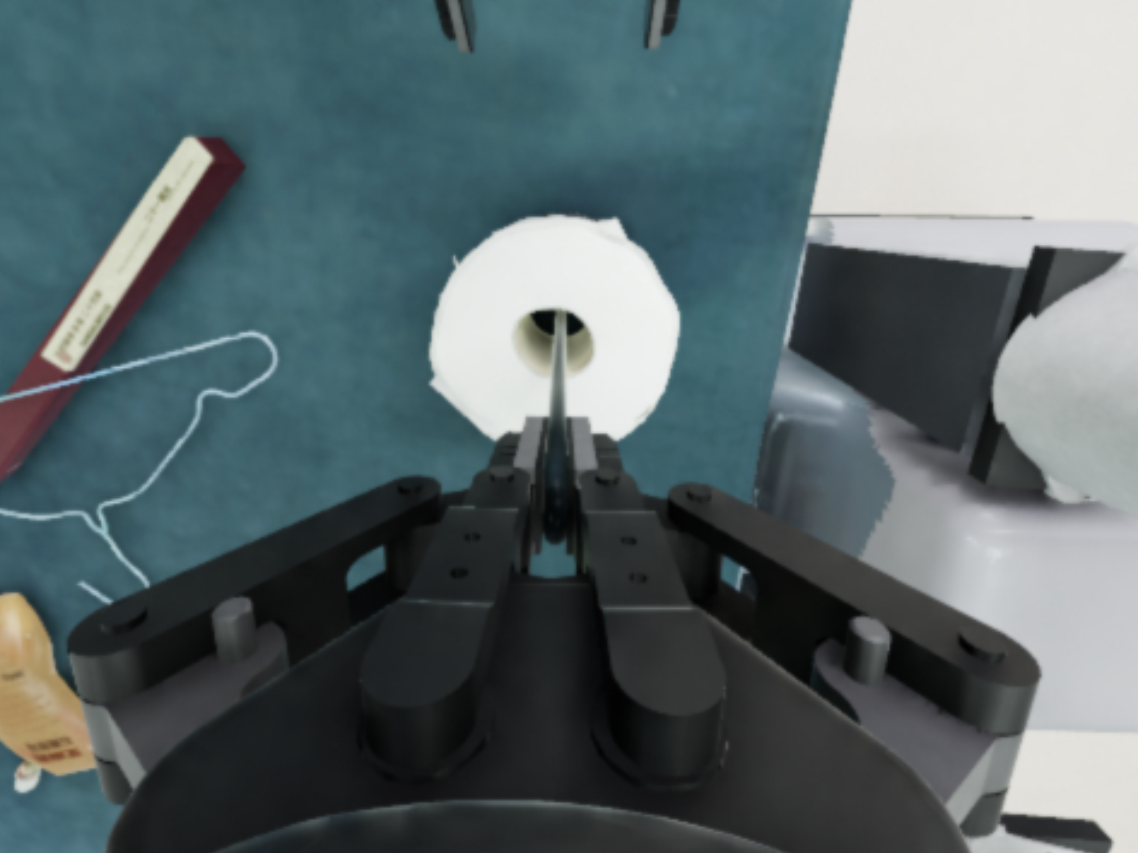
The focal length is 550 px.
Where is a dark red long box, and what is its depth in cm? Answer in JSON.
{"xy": [196, 169], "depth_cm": 34.4}
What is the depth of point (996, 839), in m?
0.48
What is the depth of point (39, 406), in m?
0.39
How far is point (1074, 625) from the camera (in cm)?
41.1
